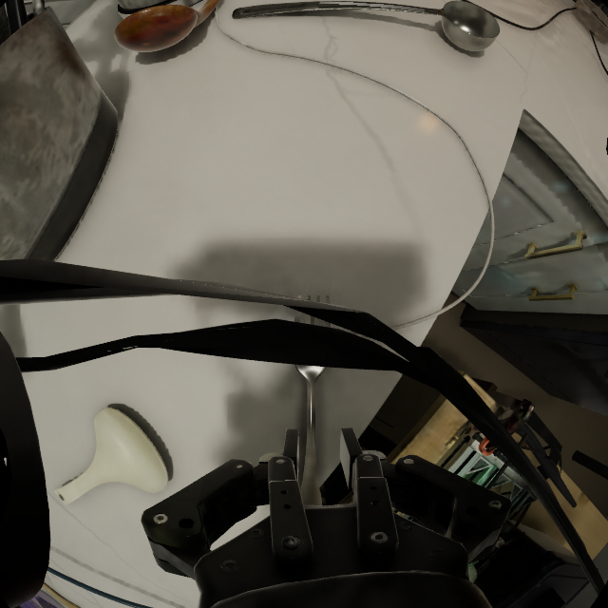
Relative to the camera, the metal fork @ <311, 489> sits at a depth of 196 mm.
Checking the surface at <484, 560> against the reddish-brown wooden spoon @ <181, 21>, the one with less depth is the reddish-brown wooden spoon @ <181, 21>.
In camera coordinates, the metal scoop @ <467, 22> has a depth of 186 mm.
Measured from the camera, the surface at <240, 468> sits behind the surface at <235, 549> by 48 mm.
